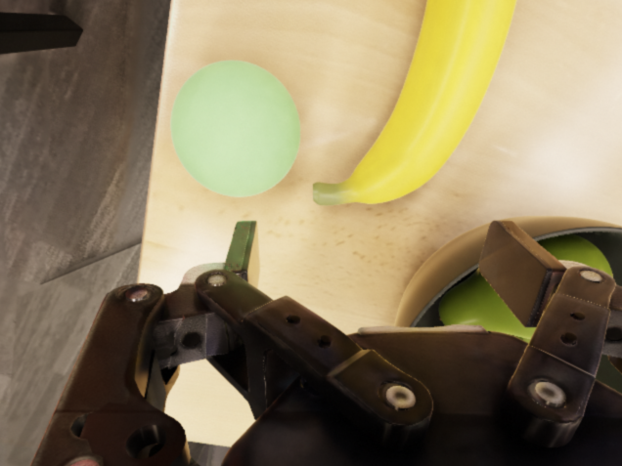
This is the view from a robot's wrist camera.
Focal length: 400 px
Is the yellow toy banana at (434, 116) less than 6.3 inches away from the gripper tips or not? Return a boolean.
true

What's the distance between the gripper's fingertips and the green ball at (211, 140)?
2.9 inches

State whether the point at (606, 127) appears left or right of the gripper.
right

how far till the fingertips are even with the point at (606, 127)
3.3 inches

